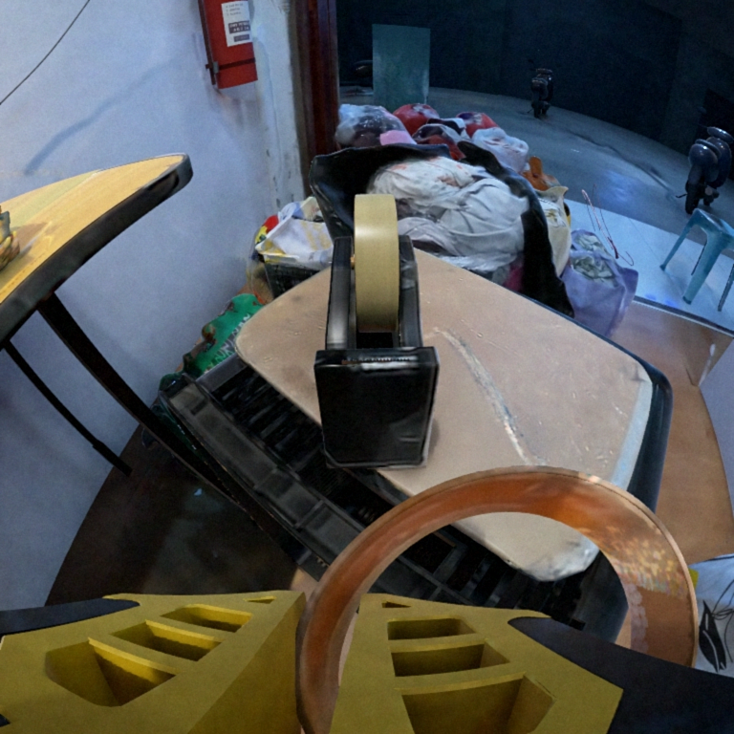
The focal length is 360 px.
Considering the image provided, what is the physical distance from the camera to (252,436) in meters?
0.227

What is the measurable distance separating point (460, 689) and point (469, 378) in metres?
0.242

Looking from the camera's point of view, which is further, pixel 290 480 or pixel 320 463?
pixel 320 463

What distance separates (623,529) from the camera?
0.199 feet

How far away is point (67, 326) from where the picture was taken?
22.4 cm

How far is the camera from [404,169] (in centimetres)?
54.8

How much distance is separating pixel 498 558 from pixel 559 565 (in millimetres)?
586

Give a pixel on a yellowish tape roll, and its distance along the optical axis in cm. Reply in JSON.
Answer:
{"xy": [383, 224], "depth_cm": 18.5}

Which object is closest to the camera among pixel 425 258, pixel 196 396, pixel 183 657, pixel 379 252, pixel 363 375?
pixel 183 657

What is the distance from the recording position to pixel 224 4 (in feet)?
1.802

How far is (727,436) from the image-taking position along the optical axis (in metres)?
0.732

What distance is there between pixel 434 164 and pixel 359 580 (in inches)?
25.23

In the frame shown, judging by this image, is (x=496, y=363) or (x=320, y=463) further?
(x=320, y=463)

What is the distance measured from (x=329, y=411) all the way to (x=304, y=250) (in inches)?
28.78

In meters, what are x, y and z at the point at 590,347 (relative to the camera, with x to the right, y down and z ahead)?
(0.195, -0.017, 0.272)

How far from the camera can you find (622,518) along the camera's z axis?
2.34 inches

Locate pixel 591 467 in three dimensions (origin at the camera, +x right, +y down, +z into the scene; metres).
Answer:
(0.149, 0.067, 0.200)

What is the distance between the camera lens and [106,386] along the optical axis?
0.927 feet
